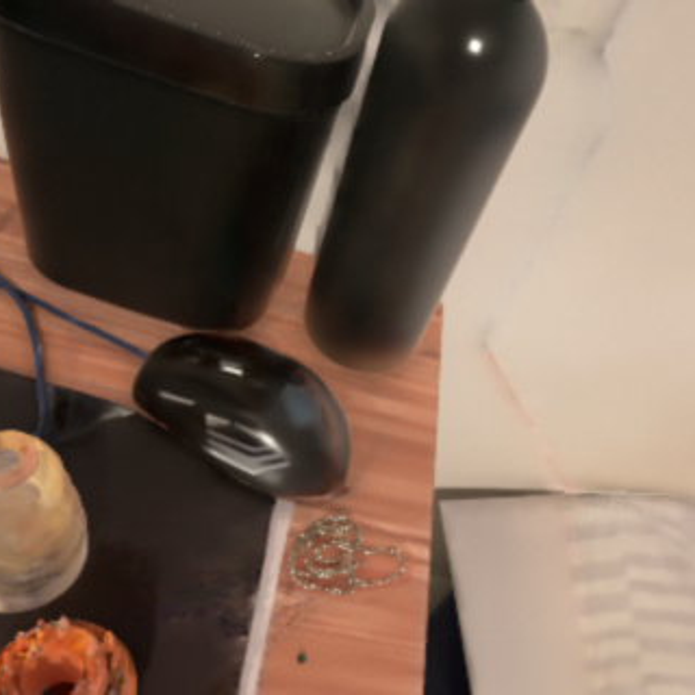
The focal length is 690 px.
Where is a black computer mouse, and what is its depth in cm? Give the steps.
Position in the image: (237, 387)
Edges: (158, 347), (347, 473)
Size in the image = sqrt((347 - 158)^2 + (473 - 347)^2) = 227 px
Actual size: about 12.4 cm
Depth = focal length * actual size / size in the image = 690 * 12.4 / 227 = 37.7 cm
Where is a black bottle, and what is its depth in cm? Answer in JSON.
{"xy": [481, 59], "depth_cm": 29.7}
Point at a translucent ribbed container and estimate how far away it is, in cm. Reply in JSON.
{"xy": [24, 496], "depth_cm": 25.0}
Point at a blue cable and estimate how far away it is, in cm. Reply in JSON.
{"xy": [35, 348], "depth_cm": 37.2}
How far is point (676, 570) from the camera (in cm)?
67.5
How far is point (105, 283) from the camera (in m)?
0.40
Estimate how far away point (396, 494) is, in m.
0.40
